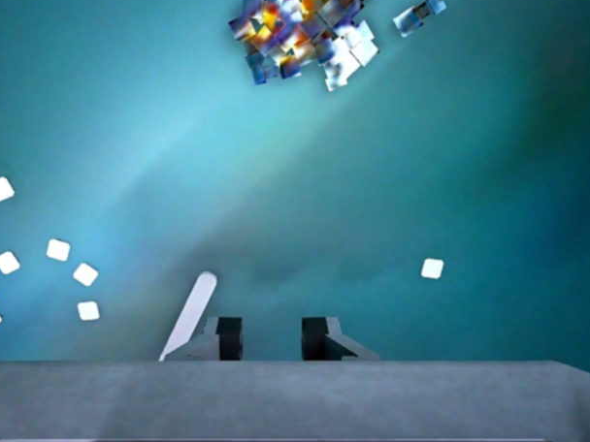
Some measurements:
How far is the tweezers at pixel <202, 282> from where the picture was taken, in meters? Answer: 0.245 meters
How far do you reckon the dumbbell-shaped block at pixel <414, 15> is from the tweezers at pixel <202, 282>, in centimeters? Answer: 14.9 centimeters
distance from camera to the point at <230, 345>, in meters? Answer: 0.199 meters
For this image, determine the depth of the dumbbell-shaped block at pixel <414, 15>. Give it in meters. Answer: 0.213 meters
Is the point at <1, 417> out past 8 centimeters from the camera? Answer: yes
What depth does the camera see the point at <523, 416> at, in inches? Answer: 5.6 inches
